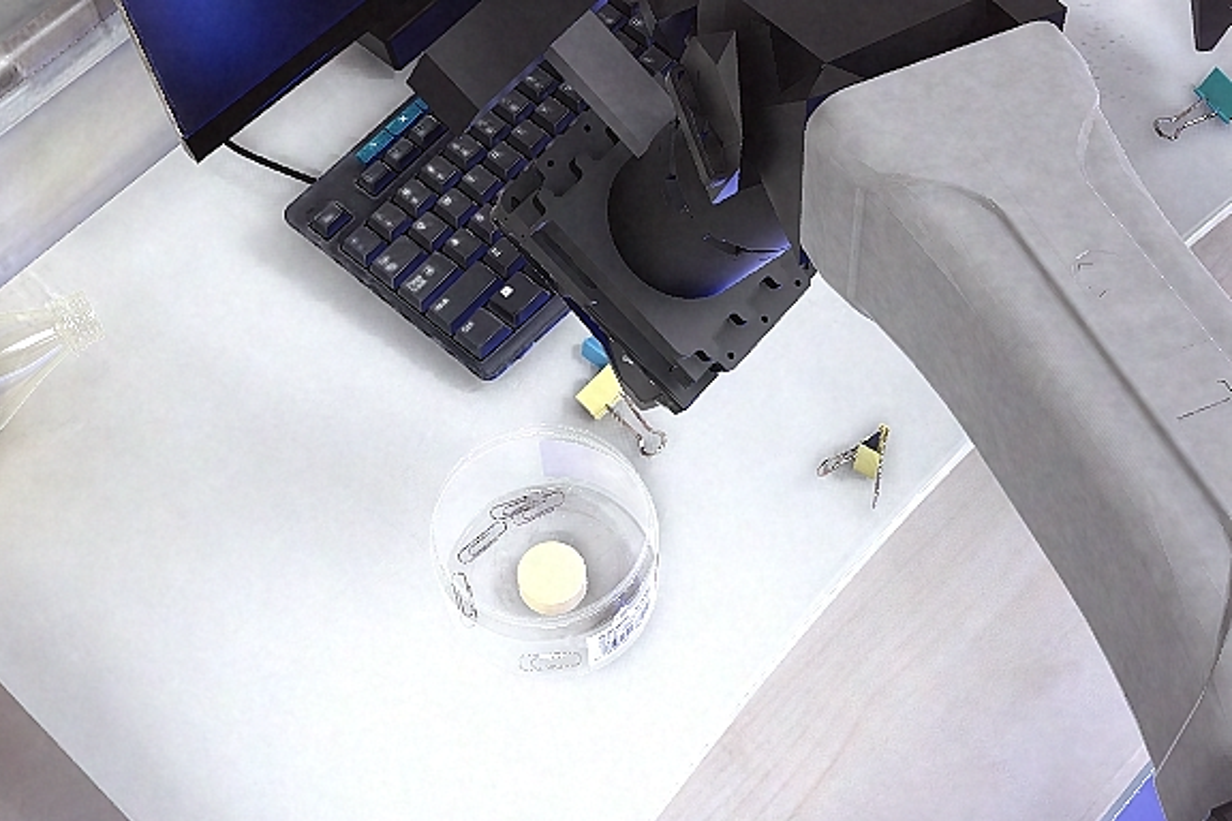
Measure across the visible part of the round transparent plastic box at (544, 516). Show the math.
Physical size ~ 11.5 cm
Edge pixels: (544, 423), (544, 679)
Size in the image = 679 - 423 = 256 px
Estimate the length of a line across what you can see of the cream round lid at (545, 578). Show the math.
Physical size ~ 3.1 cm
Edge pixels: (517, 578), (585, 578)
Size in the image = 585 - 517 = 68 px
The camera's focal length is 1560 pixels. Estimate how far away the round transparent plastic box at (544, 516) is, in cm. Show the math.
Distance from the camera = focal length * physical size / size in the image = 1560 * 11.5 / 256 = 70.1 cm
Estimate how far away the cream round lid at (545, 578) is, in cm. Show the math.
Distance from the camera = focal length * physical size / size in the image = 1560 * 3.1 / 68 = 71.1 cm
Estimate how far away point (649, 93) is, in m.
0.52
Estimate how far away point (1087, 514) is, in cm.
31.2
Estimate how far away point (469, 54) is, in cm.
49.6
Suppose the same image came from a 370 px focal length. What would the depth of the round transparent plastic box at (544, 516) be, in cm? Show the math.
Distance from the camera = focal length * physical size / size in the image = 370 * 11.5 / 256 = 16.6 cm
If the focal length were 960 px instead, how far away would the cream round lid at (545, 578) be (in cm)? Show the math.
Distance from the camera = focal length * physical size / size in the image = 960 * 3.1 / 68 = 43.8 cm
